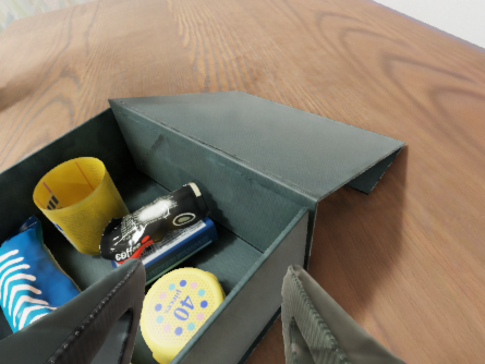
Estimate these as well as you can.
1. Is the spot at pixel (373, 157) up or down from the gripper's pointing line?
down
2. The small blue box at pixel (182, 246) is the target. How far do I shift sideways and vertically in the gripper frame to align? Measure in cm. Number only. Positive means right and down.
-2.9, 7.2
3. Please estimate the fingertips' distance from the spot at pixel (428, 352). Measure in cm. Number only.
15.6
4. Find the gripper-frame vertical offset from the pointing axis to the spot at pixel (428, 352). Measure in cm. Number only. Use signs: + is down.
9.3
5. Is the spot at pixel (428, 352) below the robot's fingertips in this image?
yes
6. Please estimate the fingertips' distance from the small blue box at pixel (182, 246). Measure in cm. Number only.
12.6
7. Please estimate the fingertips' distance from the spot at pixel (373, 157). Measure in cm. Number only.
18.4
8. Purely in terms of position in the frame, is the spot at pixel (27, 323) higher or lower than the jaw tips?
lower
